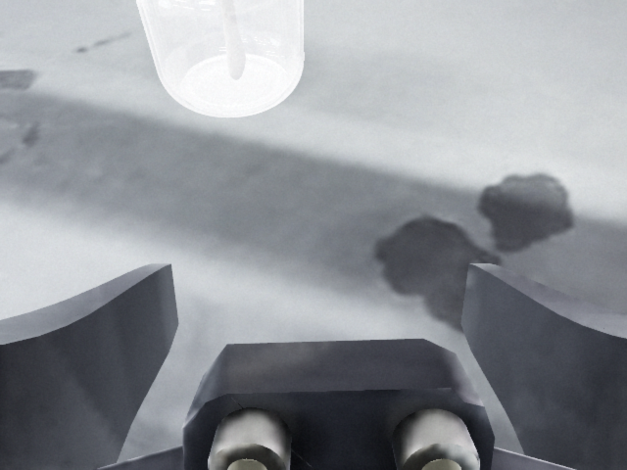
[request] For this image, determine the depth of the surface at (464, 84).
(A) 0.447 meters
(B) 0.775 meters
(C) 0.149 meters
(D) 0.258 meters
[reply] D
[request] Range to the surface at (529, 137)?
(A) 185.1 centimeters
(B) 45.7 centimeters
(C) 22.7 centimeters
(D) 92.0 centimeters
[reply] C
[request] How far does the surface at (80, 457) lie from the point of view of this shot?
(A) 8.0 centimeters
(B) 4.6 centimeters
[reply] A
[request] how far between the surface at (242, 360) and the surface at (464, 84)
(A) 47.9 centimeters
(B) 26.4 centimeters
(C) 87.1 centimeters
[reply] B
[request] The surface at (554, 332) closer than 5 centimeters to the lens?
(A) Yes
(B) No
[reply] B
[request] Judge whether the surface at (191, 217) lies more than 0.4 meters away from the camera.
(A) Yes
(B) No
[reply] B
